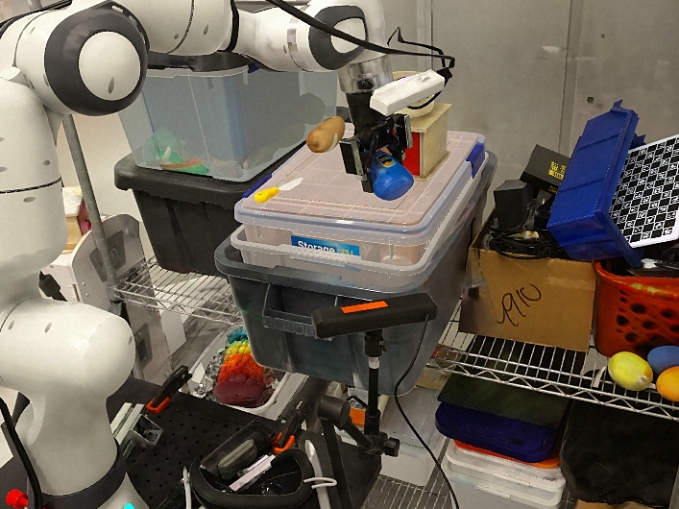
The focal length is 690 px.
1. Tell me the distance between the spot at pixel <15, 46> and the blue bin at <597, 163>. [m]
1.01 m
2. Tell me how far it is between the spot at pixel <506, 301> and the spot at pixel <530, 72>. [m]
1.04 m
3. distance camera the blue bin at <597, 163>
[m]
1.31 m
4. Give me the range from the camera to the spot at pixel <354, 338>. [m]
1.26 m
5. how far the spot at pixel <354, 338> from the spot at pixel <68, 399>
[m]
0.59 m
